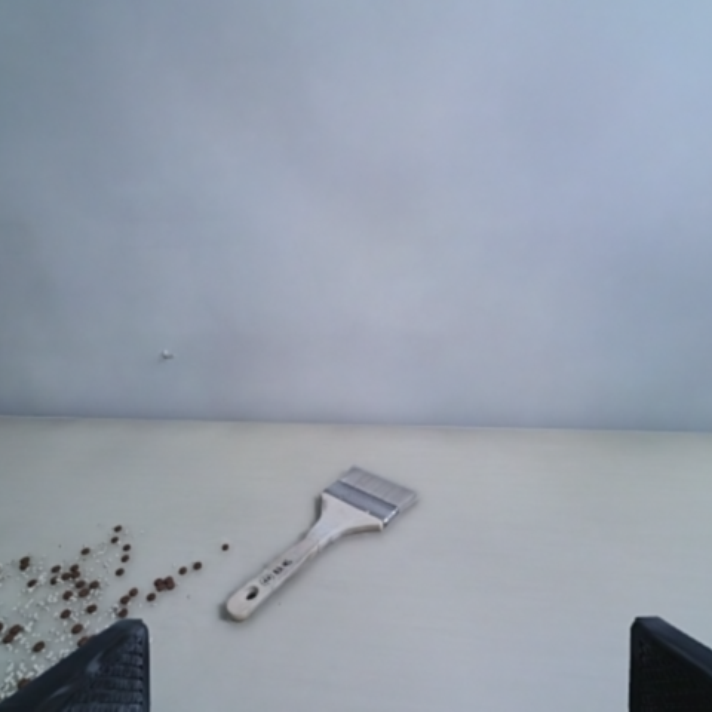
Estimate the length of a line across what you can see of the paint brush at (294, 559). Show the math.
Real size ≈ 22.9 cm
Edges: (228, 618), (389, 477)
Apparent size = √((389 − 228)² + (618 − 477)²) = 214 px
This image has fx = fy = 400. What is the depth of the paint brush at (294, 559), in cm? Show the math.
Distance = focal length × real size ÷ apparent size = 400 × 22.9 ÷ 214 = 42.8 cm
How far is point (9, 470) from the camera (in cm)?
58.9
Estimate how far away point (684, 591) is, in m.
0.35
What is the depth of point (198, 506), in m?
0.49
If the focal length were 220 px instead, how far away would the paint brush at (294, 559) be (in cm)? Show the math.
Distance = focal length × real size ÷ apparent size = 220 × 22.9 ÷ 214 = 23.5 cm
